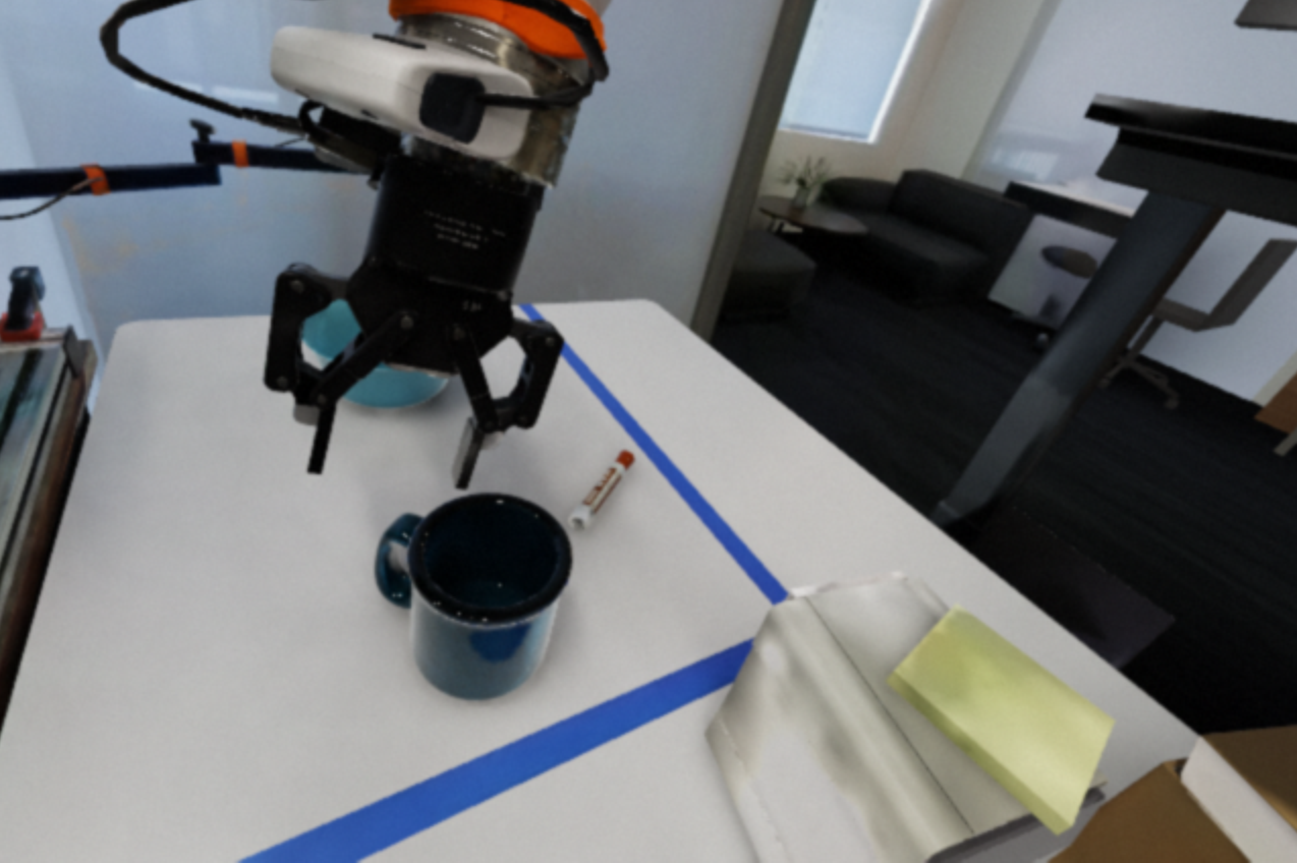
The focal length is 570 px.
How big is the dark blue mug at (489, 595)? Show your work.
Real span ≈ 12.7 cm
Endpoints: (443, 504), (530, 677)
Span in the image = √((530 − 443)² + (677 − 504)²) = 194 px
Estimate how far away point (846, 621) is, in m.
0.30
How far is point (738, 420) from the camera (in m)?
0.73
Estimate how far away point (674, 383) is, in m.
0.78
